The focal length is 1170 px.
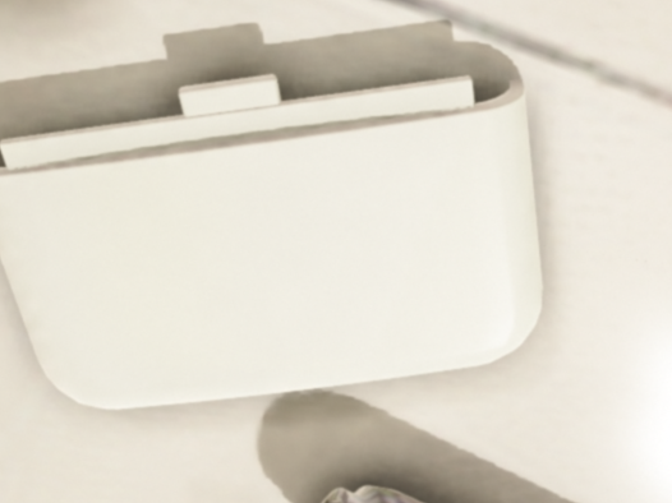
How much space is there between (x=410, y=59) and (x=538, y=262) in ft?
0.080

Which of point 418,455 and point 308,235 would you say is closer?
point 308,235

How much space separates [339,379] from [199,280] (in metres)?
0.018

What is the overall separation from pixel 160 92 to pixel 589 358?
0.053m

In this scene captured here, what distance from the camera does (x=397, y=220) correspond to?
11.2 cm

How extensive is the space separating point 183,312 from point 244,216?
13mm

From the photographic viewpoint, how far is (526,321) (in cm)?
11.8

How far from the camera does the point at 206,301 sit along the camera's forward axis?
117 millimetres

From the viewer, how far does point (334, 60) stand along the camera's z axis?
110 millimetres

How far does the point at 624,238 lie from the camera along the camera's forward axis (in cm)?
11.8

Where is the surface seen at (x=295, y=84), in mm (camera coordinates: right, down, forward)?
(-4, -16, 112)

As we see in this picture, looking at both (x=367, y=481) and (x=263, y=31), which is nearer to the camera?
(x=263, y=31)

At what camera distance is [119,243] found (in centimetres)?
11.4

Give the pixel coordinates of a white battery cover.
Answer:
(166, 215)

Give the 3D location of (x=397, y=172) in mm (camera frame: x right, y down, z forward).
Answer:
(6, -7, 109)

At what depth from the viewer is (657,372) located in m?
0.127

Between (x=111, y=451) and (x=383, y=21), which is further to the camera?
(x=111, y=451)

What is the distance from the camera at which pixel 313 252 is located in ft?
0.373
